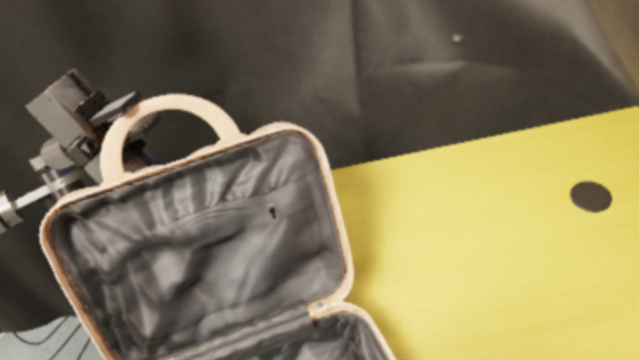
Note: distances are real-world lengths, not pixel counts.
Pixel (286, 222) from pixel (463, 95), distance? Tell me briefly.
Best guess: 61.4cm.

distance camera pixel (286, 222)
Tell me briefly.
Somewhere near 66.5cm.

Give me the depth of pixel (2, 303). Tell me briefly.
Maybe 149.8cm.

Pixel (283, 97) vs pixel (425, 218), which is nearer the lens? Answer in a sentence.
The closer one is pixel (425, 218).

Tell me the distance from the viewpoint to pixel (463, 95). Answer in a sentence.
It's 114.6cm away.

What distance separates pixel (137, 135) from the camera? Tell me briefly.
Looks like 60.3cm.

